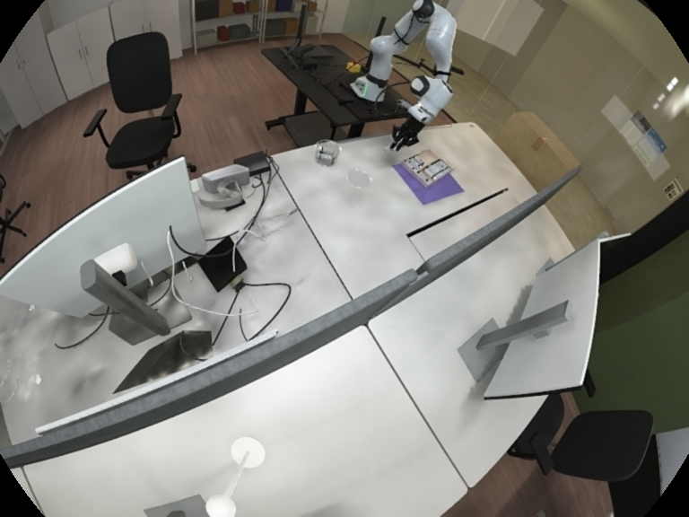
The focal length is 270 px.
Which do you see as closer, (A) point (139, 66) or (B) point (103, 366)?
(B) point (103, 366)

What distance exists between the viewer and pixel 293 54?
92.2 cm

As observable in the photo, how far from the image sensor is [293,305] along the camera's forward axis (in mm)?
859

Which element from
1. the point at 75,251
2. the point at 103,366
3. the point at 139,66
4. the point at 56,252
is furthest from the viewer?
the point at 139,66

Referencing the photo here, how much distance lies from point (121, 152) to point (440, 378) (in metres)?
2.10

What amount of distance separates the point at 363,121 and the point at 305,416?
1350mm

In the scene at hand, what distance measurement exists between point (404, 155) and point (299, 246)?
772mm

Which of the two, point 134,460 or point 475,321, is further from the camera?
point 475,321

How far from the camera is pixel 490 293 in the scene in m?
1.06

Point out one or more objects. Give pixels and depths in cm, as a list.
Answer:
- clear plastic cup (318, 158): 112.4 cm
- light wooden tray (425, 156): 135.9 cm
- purple sheet (441, 190): 126.6 cm
- large power brick (256, 166): 103.9 cm
- clear lid (361, 174): 118.3 cm

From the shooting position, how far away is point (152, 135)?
1.34 m

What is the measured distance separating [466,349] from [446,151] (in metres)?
1.12

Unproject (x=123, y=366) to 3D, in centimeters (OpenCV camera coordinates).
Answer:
(-70.8, 34.6, 62.3)

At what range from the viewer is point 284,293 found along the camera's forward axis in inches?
34.24

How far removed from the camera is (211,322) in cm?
77.0

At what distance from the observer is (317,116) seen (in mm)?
2137

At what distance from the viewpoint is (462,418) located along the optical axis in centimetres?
79.5

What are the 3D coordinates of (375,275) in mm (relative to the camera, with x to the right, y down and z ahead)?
(111, 60, 975)
